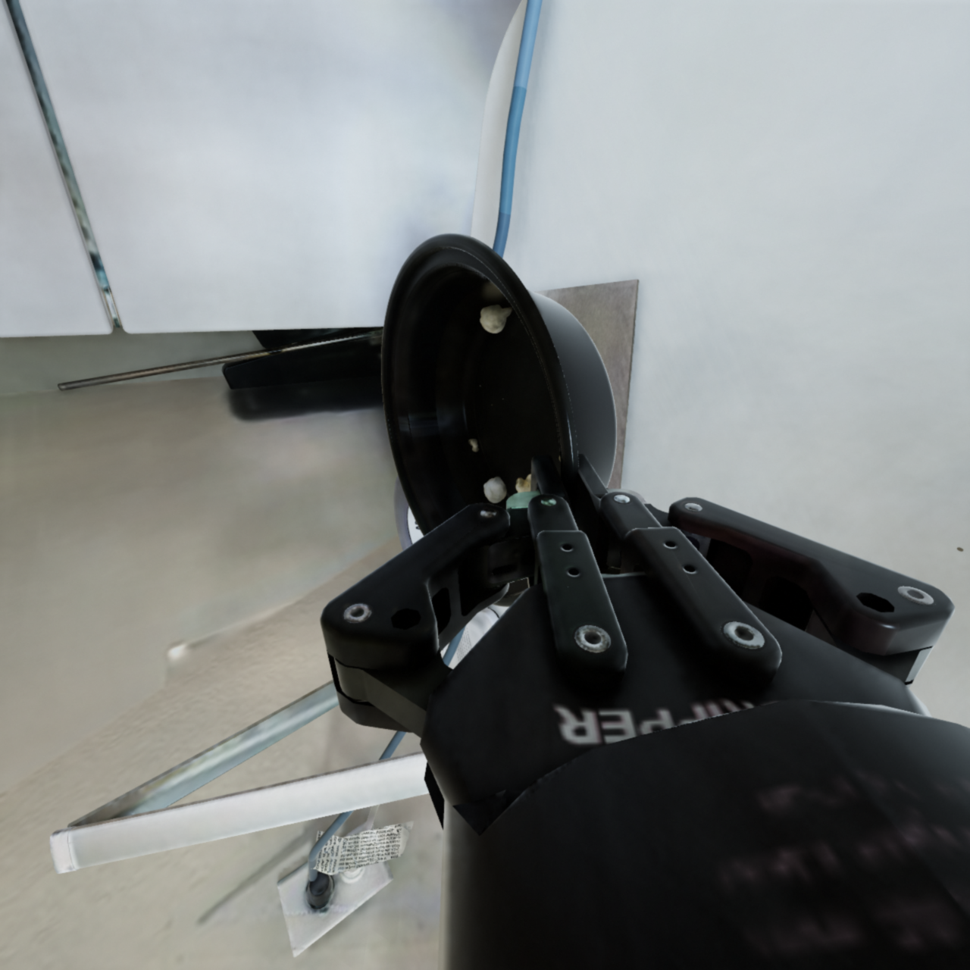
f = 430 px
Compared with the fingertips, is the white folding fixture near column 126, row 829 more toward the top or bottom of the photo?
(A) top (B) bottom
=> B
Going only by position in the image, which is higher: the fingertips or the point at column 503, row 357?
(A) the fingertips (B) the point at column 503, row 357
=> B
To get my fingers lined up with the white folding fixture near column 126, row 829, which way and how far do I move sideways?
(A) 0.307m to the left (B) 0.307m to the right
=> A
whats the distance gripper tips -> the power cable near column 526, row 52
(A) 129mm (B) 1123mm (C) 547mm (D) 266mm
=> D
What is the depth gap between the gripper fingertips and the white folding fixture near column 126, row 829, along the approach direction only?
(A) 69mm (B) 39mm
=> B
